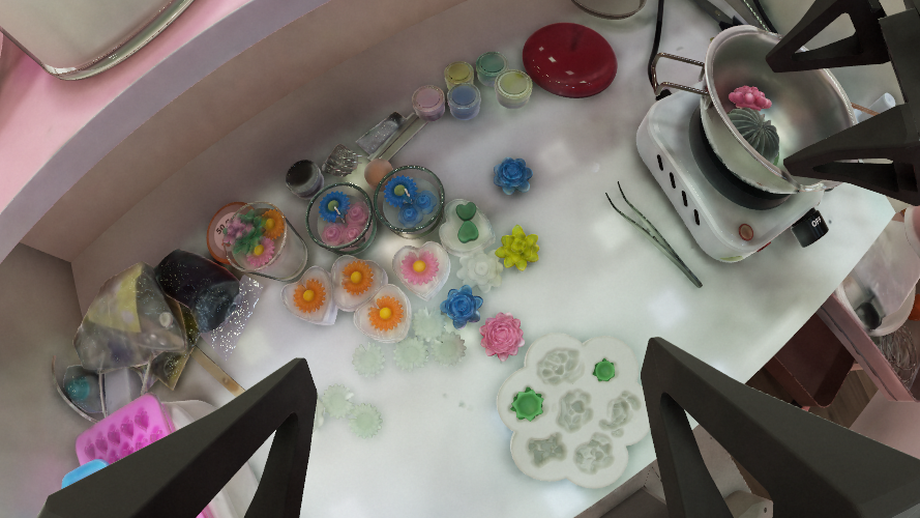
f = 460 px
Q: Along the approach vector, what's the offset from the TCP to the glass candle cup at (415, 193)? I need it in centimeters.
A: 25.5
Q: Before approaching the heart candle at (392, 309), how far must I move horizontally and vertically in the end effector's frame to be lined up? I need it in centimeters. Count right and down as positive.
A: [-6.3, 12.6]
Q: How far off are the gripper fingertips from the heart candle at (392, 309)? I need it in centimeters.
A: 24.5
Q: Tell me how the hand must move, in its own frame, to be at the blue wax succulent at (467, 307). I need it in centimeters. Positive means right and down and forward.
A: [-0.6, 12.9, 20.7]
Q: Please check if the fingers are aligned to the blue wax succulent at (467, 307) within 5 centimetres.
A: No
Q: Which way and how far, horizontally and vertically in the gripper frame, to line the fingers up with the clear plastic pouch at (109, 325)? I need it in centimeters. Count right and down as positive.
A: [-33.4, 13.1]
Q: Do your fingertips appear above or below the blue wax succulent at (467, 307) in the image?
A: Below
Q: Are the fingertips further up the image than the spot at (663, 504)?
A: Yes
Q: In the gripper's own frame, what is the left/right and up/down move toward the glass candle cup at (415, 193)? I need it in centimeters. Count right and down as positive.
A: [-4.7, 5.2]
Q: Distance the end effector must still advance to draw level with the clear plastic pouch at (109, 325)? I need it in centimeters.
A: 16.8
